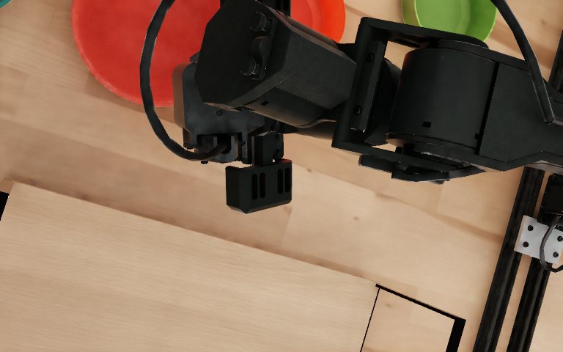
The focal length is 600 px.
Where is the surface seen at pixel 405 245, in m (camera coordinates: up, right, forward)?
(-0.085, 0.152, 0.733)

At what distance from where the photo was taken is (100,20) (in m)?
0.570

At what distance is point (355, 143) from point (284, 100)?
4.7cm

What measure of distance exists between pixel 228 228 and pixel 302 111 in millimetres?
331

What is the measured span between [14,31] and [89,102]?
92 millimetres

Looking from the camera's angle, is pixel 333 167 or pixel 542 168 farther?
pixel 333 167

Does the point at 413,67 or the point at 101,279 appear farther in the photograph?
the point at 101,279

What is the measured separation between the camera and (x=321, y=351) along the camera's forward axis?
0.646 meters

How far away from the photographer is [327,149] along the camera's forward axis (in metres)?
0.684

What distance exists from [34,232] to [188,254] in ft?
0.467

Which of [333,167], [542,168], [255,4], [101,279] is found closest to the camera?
[255,4]

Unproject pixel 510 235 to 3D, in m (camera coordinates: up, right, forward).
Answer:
(-0.078, 0.303, 0.787)

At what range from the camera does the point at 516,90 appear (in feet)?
1.050

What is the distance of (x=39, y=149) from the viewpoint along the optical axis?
568 millimetres

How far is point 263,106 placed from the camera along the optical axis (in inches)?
12.75

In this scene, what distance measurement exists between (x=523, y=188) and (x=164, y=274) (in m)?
0.491

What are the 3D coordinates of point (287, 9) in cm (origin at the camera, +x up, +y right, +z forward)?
(12.7, 0.5, 45.2)

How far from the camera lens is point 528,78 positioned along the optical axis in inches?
12.66

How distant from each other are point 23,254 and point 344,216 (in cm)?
34.9

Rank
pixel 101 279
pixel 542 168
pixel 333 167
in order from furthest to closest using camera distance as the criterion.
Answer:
pixel 333 167 > pixel 101 279 > pixel 542 168

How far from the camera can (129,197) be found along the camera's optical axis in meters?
0.603

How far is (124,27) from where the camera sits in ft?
1.923
